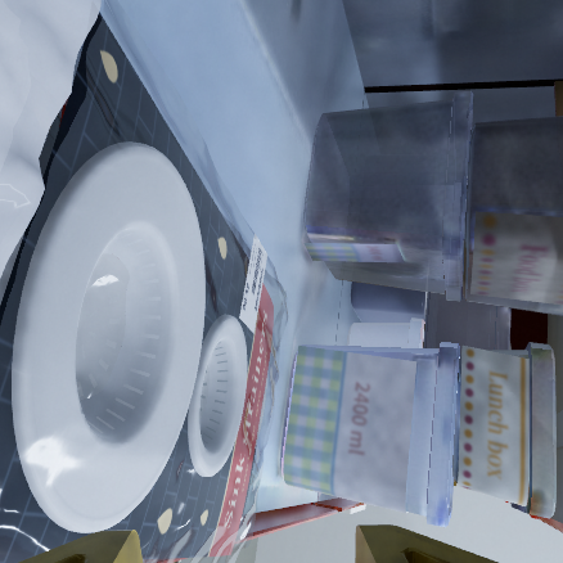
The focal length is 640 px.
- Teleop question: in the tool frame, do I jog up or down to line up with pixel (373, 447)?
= down
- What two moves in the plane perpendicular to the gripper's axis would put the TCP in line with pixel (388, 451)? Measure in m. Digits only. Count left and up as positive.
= -0.11, -0.26
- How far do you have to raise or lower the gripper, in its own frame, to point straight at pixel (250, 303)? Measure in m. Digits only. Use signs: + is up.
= -0.06
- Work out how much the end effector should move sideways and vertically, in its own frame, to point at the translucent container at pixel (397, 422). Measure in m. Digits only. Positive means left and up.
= -0.12, -0.24
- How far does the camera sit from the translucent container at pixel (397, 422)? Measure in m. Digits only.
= 0.50
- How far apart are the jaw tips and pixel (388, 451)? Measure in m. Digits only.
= 0.45
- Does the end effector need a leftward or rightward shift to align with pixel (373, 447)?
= right
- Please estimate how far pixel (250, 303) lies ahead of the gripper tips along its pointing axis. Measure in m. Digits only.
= 0.19
